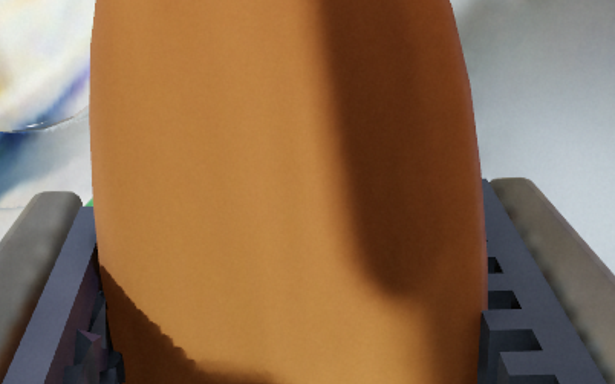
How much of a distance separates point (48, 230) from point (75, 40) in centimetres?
16.4

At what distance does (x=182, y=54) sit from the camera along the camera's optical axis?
0.044 metres

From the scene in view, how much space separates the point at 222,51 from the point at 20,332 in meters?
0.018

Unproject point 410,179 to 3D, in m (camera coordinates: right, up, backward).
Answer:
(0.004, 0.001, -0.043)

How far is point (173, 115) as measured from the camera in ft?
0.151

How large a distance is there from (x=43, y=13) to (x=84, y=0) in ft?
0.033

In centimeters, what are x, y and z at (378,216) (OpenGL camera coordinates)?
(0.3, -0.1, -4.4)

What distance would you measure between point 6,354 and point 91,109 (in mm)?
13

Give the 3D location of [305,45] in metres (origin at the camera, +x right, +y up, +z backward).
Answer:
(0.000, 0.006, -0.041)

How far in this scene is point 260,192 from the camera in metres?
0.046

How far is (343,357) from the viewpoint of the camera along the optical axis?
50 mm

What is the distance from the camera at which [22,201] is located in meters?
0.218

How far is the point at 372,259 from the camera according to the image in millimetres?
46

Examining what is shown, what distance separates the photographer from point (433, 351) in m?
0.049

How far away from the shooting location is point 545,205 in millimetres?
62

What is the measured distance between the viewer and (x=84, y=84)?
216 millimetres
